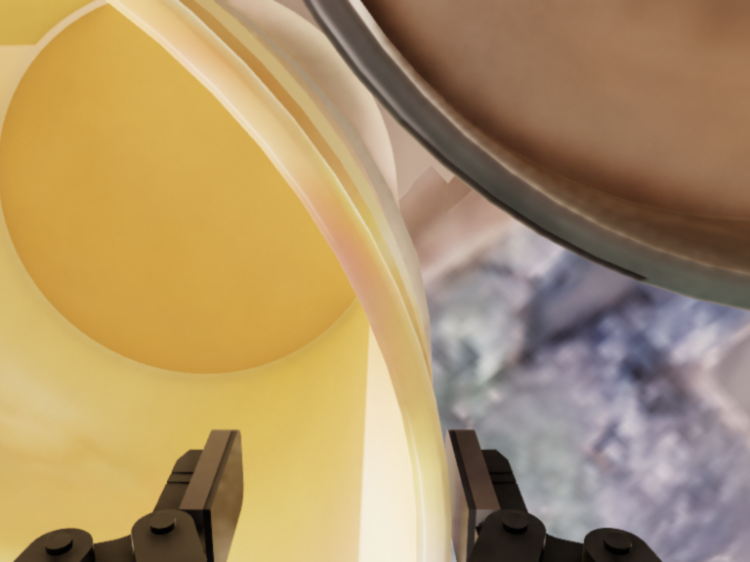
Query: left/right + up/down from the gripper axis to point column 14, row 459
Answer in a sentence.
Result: It's 19.9 cm left and 13.0 cm down in the gripper's frame.
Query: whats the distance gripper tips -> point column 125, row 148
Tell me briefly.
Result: Around 40.2 cm to point column 125, row 148.
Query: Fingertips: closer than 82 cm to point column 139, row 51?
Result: yes
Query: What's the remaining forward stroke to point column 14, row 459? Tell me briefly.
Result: 22.3 cm along the approach axis.
